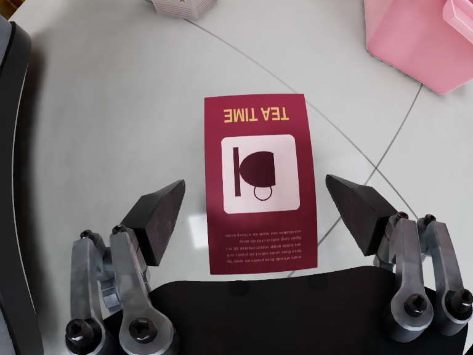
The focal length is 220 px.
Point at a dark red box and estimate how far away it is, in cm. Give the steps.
Location: (265, 152)
Opposite edges: (205, 186), (314, 180)
Apparent span = √((314 - 205)² + (186 - 180)²) = 109 px
Actual span ≈ 6.1 cm
Depth = focal length · actual span / apparent span = 220 · 6.1 / 109 = 12.3 cm
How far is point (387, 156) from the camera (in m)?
0.20
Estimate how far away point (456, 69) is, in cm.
13.9
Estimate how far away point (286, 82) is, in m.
0.21
